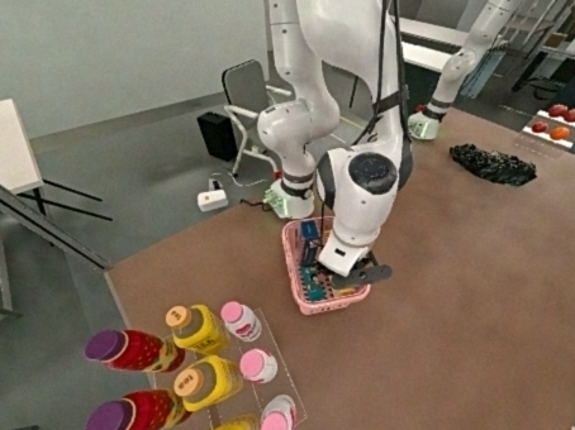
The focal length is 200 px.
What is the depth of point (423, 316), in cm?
63.7
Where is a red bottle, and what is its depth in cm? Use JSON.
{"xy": [107, 349], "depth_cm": 25.3}
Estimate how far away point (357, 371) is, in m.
0.544
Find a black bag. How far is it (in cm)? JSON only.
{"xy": [508, 173], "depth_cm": 101.2}
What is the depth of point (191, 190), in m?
1.931
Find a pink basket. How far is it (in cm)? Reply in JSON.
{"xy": [290, 239], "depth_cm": 67.2}
